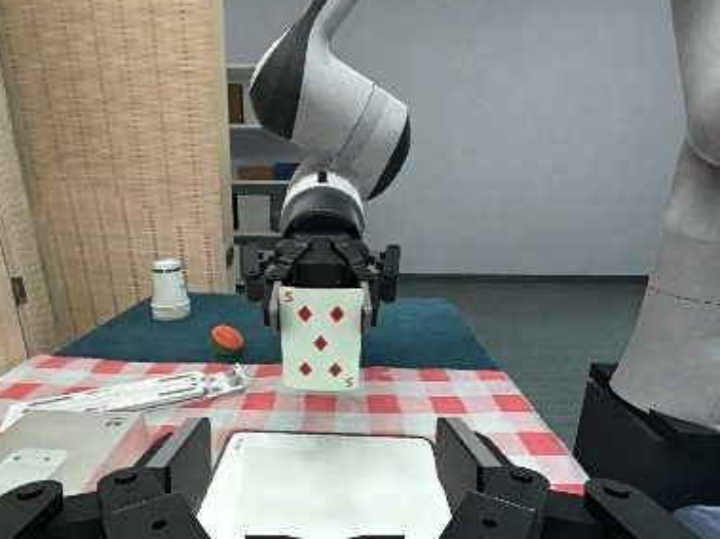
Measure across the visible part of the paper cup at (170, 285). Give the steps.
Real size ~ 10.1 cm
Edges: (170, 258), (170, 306)
Apparent size = 306 - 258 = 48 px
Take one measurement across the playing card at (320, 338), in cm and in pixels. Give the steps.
Real size ~ 5.6 cm
Edges: (281, 338), (360, 340)
Apparent size = sqrt((360 - 281)**2 + (340 - 338)**2) = 79 px
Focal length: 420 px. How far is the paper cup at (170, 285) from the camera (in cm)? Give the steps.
Depth = focal length * real size / apparent size = 420 * 10.1 / 48 = 88.4 cm
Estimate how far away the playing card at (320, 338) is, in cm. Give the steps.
Depth = focal length * real size / apparent size = 420 * 5.6 / 79 = 29.8 cm
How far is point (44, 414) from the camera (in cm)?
42.9
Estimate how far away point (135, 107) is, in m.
0.963
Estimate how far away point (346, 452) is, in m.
0.437
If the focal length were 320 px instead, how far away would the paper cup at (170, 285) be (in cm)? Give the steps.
Depth = focal length * real size / apparent size = 320 * 10.1 / 48 = 67.3 cm
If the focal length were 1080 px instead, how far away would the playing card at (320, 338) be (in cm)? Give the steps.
Depth = focal length * real size / apparent size = 1080 * 5.6 / 79 = 76.6 cm
